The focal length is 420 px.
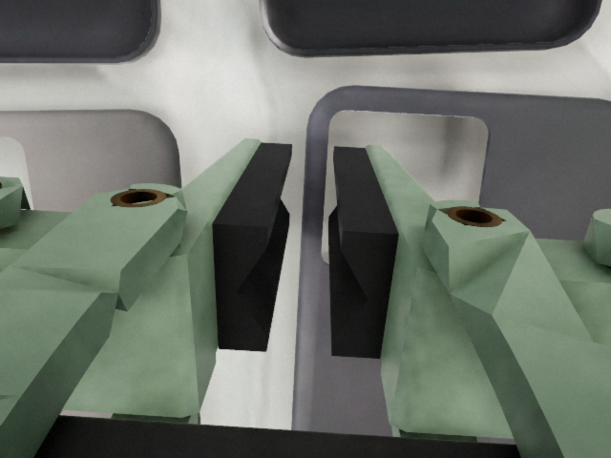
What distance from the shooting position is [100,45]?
105mm

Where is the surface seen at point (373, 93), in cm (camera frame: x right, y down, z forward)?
(1.6, -3.2, 9.9)

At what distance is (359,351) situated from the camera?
6.5cm

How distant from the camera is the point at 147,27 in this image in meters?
0.104

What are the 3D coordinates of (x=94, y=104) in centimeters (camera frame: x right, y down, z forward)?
(-5.5, -3.2, 10.9)

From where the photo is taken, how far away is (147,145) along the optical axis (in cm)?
10.4

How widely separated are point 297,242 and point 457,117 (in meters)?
0.052

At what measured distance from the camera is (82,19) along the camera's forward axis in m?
0.104

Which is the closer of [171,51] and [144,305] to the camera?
[144,305]

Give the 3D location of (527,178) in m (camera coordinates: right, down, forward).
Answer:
(0.054, -0.012, 0.102)

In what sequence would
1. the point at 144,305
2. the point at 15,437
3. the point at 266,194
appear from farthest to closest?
the point at 266,194 > the point at 144,305 > the point at 15,437

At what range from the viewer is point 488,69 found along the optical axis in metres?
0.108

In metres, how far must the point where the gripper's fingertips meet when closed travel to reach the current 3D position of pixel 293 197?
0.009

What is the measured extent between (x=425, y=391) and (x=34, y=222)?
52mm

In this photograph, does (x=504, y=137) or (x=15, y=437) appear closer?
(x=15, y=437)

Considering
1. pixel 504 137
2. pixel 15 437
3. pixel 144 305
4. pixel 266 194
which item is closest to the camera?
pixel 15 437

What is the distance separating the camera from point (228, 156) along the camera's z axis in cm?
8.5

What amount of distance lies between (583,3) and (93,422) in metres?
0.130

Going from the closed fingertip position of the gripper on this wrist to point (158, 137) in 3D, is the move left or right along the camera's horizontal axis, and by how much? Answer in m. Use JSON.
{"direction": "left", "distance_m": 0.037}

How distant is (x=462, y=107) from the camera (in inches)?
3.89

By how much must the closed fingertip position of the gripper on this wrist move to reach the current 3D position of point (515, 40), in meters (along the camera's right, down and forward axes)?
(0.052, -0.038, 0.003)

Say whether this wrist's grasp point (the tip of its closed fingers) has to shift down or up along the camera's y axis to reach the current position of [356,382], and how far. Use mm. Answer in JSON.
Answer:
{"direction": "down", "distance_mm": 51}

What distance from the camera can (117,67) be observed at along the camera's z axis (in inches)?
4.26

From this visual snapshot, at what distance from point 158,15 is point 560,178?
103 millimetres

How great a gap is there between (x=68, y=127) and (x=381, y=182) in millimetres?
78

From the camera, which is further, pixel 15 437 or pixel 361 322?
pixel 361 322
